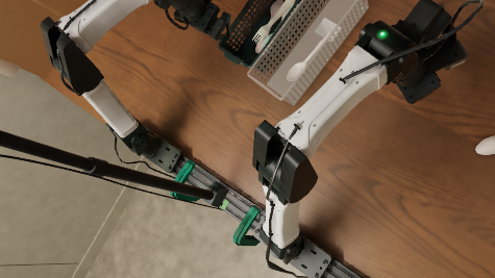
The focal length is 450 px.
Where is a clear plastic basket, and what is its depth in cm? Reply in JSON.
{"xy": [340, 22], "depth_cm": 104.7}
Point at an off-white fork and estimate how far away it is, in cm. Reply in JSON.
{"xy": [264, 29], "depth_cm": 119.7}
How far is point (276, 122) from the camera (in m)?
1.167
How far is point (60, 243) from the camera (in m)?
1.988
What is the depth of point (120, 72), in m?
1.388
